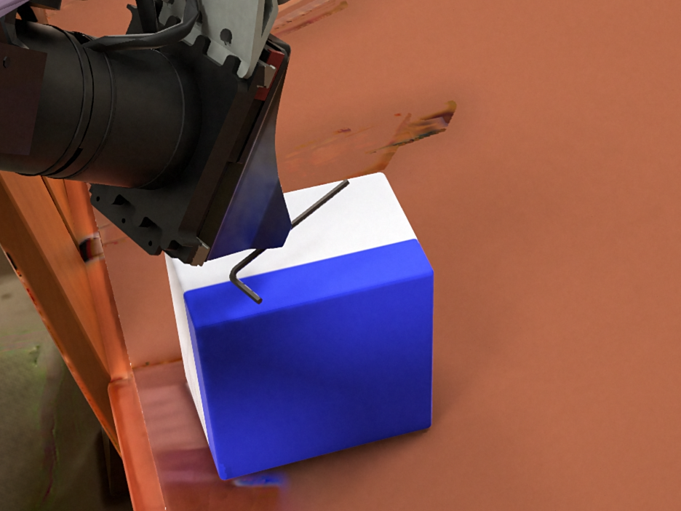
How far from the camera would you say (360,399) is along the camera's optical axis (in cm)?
73.5

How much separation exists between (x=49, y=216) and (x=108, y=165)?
274mm

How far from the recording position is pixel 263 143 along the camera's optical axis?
597mm

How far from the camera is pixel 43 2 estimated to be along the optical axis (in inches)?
19.88

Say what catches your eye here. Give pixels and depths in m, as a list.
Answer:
- thin bent rod [256,253]: 0.664 m

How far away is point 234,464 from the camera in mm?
742

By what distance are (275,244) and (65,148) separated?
162 millimetres

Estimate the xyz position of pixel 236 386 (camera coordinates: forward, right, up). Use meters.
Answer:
(0.699, -0.052, -0.065)

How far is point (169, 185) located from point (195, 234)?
0.023 m

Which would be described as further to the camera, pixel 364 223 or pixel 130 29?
pixel 364 223

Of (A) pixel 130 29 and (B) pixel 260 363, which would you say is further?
(B) pixel 260 363

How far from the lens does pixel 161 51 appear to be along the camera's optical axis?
580 millimetres

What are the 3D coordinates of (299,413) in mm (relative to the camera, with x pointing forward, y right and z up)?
(729, -21, -82)

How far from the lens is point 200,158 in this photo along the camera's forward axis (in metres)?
0.561

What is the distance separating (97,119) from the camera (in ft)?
1.715

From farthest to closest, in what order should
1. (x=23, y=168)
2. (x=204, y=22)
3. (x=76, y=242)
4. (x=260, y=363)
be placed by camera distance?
(x=76, y=242), (x=260, y=363), (x=204, y=22), (x=23, y=168)

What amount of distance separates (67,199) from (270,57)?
1.326 ft

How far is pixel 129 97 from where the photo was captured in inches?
20.98
